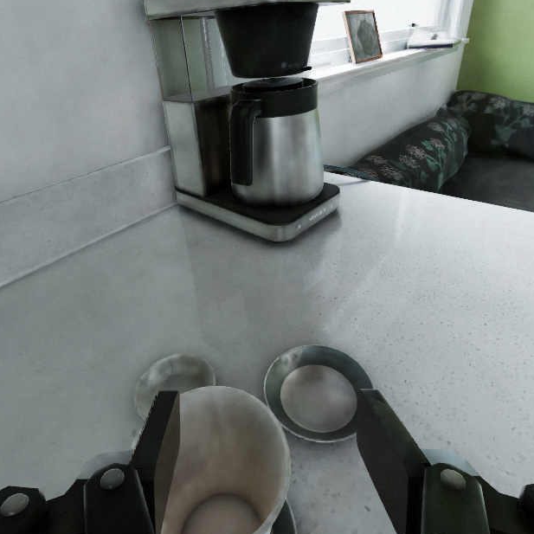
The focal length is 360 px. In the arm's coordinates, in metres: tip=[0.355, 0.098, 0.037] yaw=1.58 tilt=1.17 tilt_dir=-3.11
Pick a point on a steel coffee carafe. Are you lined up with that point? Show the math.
Steel coffee carafe: at (263, 162)
Going straight down, the gripper lands at: (275, 509)
Offset right in the picture ≈ 0.015 m, ignoring height (the point only appears left of the landing spot because of the viewpoint)
Offset up in the picture ≈ 0.418 m
Picture right, in the arm's axes = (cos(yaw), sin(yaw)) = (cos(1.58), sin(1.58)) = (-0.009, 1.000)
Picture up, in the arm's axes = (-sin(yaw), cos(yaw)) = (-1.000, -0.009)
Move = offset right * picture right + offset up * picture up = 0.015 * (-0.009, 1.000) + 0.418 * (-1.000, -0.009) = (-0.418, 0.011) m
New position = tip + move = (0.355, 0.098) + (-0.418, 0.011) = (-0.063, 0.109) m
Distance to move = sqrt((-0.418)^2 + 0.011^2) = 0.418 m
Lined up (within 0.02 m)? 0.418 >= 0.02, so no
